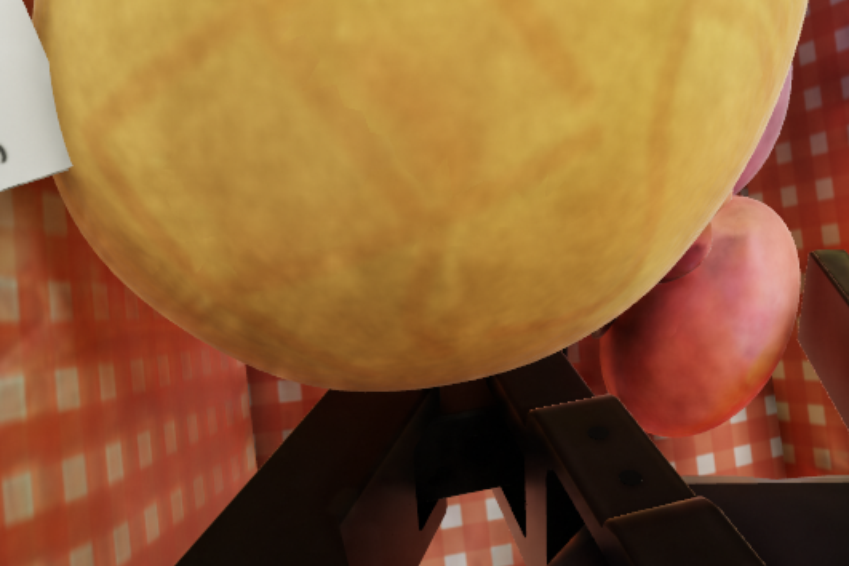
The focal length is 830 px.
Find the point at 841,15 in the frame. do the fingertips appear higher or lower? The fingertips are lower in the frame.
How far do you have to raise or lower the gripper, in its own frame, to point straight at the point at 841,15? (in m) Move the gripper 0.051 m up.
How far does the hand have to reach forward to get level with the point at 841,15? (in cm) The point at 841,15 is 3.5 cm ahead.
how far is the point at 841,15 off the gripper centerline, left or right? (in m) 0.037 m right.
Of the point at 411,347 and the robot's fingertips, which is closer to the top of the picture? The robot's fingertips are nearer the top of the picture than the point at 411,347.
